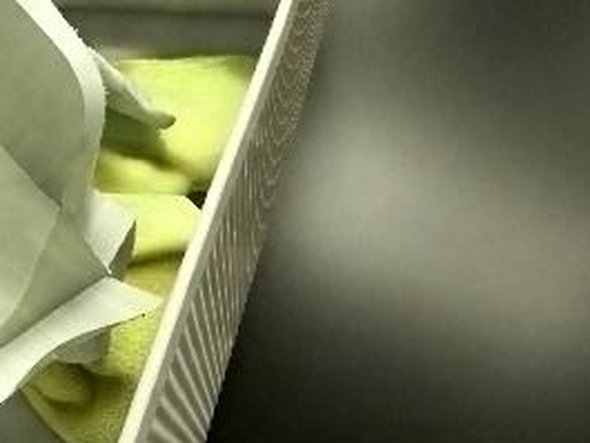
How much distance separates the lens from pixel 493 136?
1.208 feet

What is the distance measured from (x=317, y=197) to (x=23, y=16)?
8.73 inches

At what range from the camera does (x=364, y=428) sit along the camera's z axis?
0.283 metres

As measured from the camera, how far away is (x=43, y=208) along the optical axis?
0.493ft

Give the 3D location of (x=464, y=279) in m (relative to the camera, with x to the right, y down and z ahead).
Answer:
(0.073, 0.030, 0.324)

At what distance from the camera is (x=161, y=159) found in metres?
0.304

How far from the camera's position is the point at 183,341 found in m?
0.145

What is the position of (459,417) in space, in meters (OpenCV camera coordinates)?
(0.064, 0.090, 0.290)

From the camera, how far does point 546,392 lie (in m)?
0.299

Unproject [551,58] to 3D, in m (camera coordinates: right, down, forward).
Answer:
(0.131, -0.094, 0.397)

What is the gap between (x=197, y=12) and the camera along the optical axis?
1.356ft

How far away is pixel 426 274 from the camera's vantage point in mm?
324

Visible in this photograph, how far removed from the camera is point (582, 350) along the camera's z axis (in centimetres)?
31.0

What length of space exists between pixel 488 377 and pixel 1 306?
0.759 feet

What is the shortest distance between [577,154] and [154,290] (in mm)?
239
